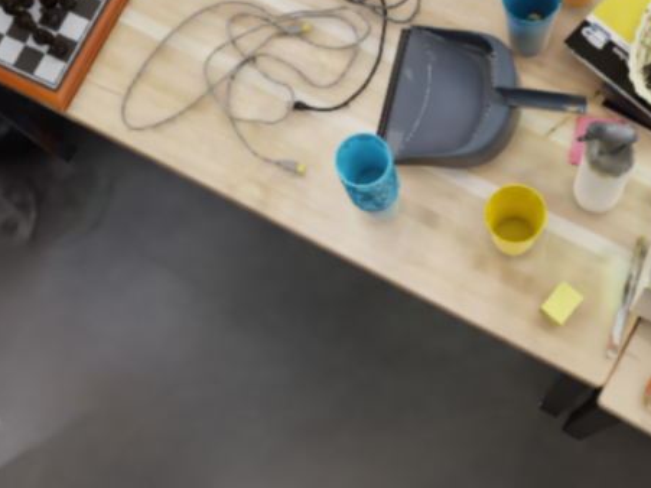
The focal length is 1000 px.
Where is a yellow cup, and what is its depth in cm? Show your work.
Position in the image: (513, 205)
Edges: (493, 238), (538, 193)
Size in pixels = sqrt((538 - 493)**2 + (238 - 193)**2) = 64 px
Real size ~ 9.0 cm
Distance = focal length * real size / size in pixels = 1000 * 9.0 / 64 = 140.6 cm
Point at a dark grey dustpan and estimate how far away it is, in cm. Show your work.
Position in the image: (469, 88)
Edges: (476, 167), (491, 34)
Size in pixels = sqrt((491 - 476)**2 + (167 - 34)**2) = 134 px
Real size ~ 20.1 cm
Distance = focal length * real size / size in pixels = 1000 * 20.1 / 134 = 150.0 cm
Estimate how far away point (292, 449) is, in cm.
245.7
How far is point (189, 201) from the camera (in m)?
2.610
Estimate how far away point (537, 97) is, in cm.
148.9
